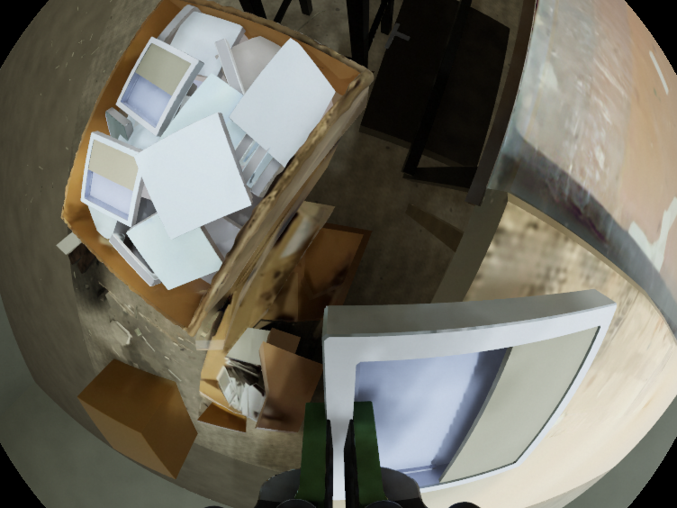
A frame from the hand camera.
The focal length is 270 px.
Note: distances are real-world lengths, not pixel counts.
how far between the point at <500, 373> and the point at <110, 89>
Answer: 583 millimetres.
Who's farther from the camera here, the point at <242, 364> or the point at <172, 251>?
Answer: The point at <242, 364>.
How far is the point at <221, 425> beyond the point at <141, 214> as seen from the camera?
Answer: 875 millimetres.
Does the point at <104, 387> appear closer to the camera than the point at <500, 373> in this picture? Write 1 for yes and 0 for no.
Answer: 0
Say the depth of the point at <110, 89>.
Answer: 269 millimetres.
